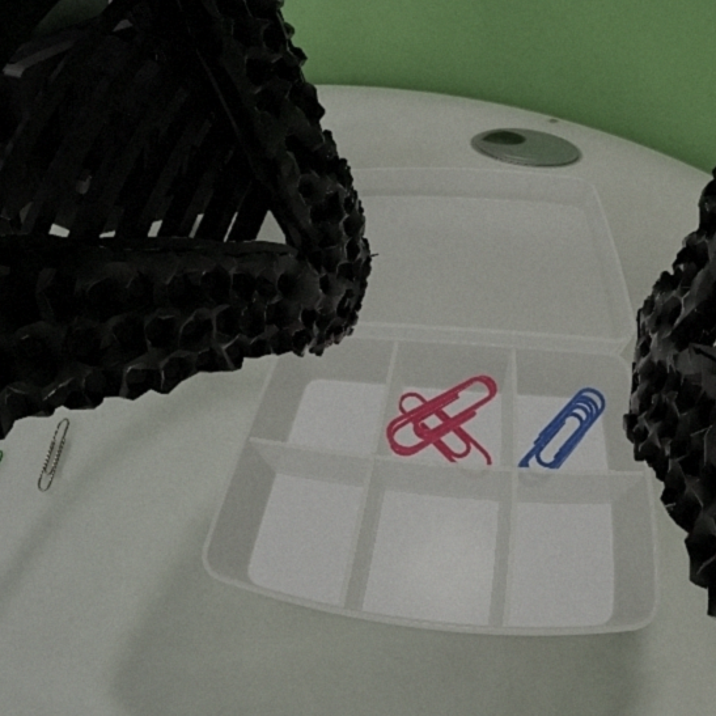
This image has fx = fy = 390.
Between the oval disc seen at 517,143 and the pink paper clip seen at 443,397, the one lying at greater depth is the oval disc.
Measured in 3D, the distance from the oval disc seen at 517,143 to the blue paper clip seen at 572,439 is 193 mm.
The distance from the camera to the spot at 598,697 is 45 mm.
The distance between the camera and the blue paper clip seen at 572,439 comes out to 73 mm.
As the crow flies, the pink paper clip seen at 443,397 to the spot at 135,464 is 86 mm.
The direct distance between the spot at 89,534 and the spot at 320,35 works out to 489 mm.
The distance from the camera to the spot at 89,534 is 84 mm.
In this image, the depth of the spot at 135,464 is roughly 97 mm.
